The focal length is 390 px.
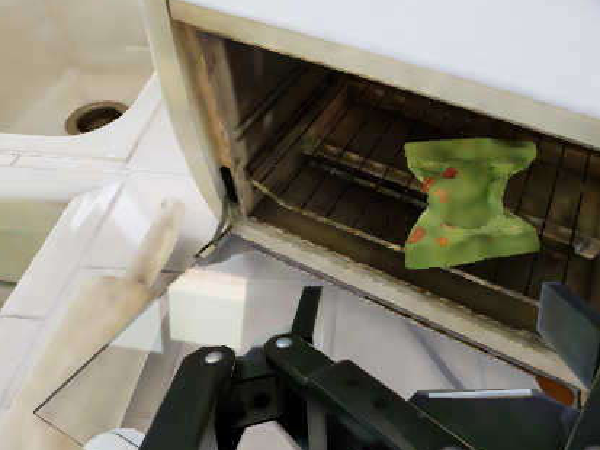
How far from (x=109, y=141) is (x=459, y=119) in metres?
0.365

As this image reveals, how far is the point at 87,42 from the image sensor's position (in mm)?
847

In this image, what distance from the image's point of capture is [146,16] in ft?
0.705

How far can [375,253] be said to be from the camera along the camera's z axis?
11.96 inches

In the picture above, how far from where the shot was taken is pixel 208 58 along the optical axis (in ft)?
0.739

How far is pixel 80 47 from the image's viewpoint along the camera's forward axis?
85.7 centimetres

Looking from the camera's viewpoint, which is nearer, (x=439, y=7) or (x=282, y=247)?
(x=439, y=7)

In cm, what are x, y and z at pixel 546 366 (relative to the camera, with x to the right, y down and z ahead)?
(16.2, 9.3, 23.7)

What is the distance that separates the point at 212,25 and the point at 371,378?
0.585 feet

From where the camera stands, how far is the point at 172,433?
0.083 meters

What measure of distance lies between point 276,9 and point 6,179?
0.367 meters

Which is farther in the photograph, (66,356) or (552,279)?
(552,279)

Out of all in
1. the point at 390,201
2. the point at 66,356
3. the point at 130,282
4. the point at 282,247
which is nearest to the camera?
the point at 66,356

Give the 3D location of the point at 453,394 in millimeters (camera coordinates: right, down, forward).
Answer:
(37, 40, 89)

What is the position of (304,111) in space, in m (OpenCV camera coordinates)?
(0.007, -0.098, 0.346)

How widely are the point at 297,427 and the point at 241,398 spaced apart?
0.061 feet

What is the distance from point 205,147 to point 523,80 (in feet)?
0.629

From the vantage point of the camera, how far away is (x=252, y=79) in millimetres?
271

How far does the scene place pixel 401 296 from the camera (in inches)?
10.80

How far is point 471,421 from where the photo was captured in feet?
0.263

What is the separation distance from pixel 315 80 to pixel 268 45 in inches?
6.73

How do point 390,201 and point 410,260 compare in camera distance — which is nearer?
point 410,260

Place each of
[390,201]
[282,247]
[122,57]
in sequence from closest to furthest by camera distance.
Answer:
[282,247] → [390,201] → [122,57]
